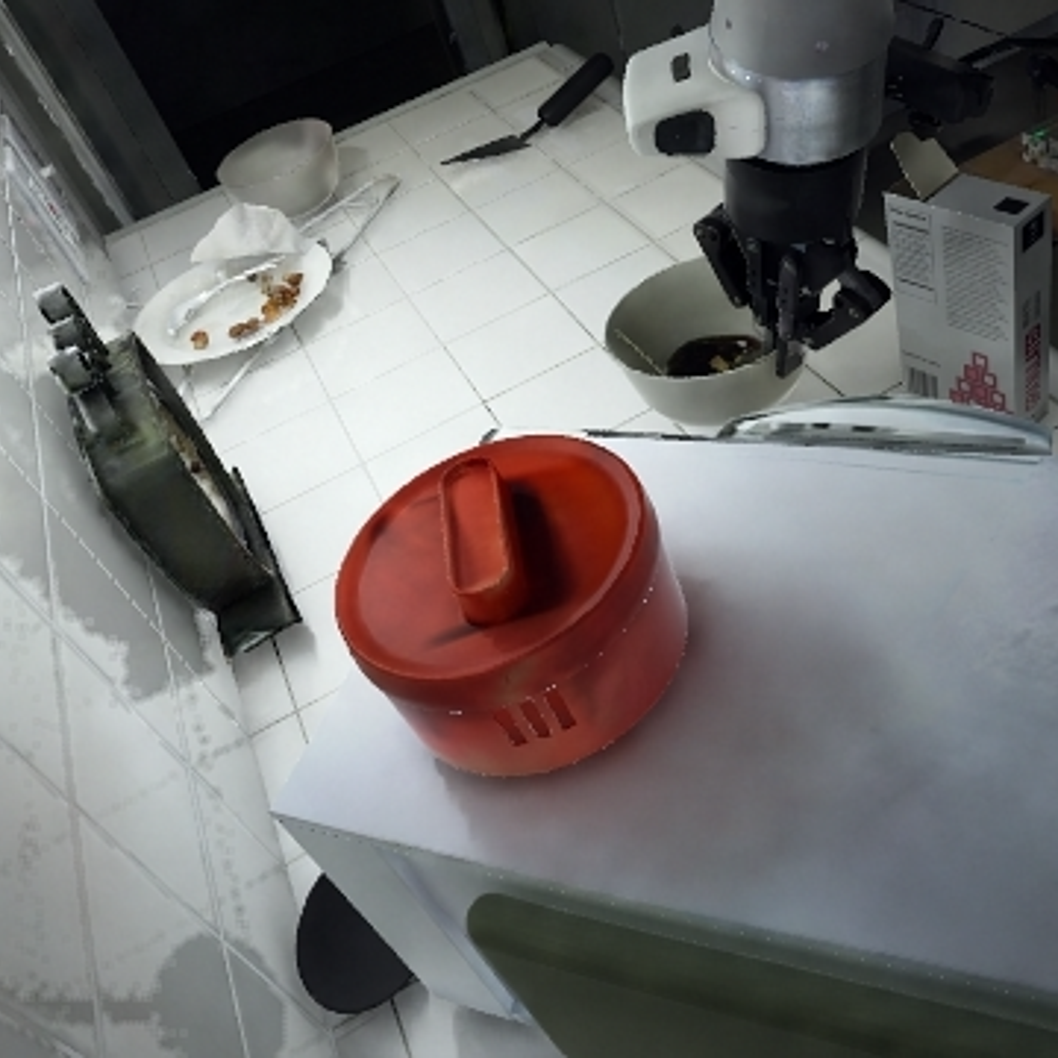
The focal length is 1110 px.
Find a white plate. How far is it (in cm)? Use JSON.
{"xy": [189, 318], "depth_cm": 113.7}
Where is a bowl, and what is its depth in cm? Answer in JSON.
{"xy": [263, 160], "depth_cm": 131.8}
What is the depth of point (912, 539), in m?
0.44
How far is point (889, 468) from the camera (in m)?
0.47
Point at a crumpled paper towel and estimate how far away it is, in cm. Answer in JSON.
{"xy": [242, 221], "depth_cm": 110.5}
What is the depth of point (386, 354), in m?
1.02
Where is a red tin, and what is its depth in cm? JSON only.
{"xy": [468, 583], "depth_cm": 38.0}
